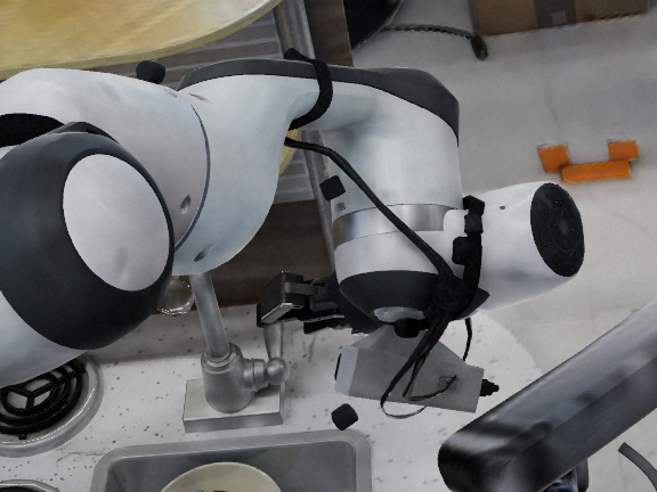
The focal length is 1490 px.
The vector from the tap lever at (281, 370) to the tap spout at (215, 321) has a length of 0.3 ft.
The vector from the point at (616, 196) to the orange bracket at (556, 154) has a length of 0.4 ft.
The vector from the point at (382, 62) to the point at (559, 148) has a length of 1.5 ft.
The vector from the point at (560, 137) to the point at (183, 443) has a length of 4.2 ft.
